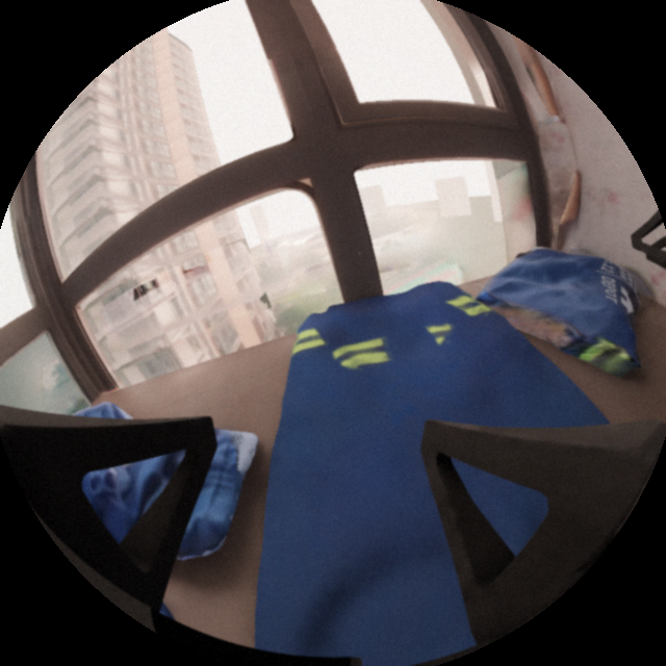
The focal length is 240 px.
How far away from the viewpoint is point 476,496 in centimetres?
10.9

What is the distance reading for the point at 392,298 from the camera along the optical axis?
0.42 m

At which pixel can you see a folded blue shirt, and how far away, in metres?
(562, 285), 0.240 metres

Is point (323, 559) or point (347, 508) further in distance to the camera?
point (347, 508)

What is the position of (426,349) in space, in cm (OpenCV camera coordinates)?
(11.2, 1.9, 27.3)

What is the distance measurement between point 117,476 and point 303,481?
21.1 centimetres

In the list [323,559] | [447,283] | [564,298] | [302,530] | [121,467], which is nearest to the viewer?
[323,559]

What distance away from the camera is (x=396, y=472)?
147 mm

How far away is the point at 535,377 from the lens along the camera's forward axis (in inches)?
6.61

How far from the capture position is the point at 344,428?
196mm

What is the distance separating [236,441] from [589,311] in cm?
41.6

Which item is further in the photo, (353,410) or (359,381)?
(359,381)

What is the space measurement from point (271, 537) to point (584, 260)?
1.924 ft

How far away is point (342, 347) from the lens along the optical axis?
0.32 meters

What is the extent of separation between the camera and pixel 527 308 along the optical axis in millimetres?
231

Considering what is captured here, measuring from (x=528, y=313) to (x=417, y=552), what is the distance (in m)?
0.28

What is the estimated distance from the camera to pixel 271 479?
0.17 metres

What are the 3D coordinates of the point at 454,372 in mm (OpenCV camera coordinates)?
(118, 38, 211)
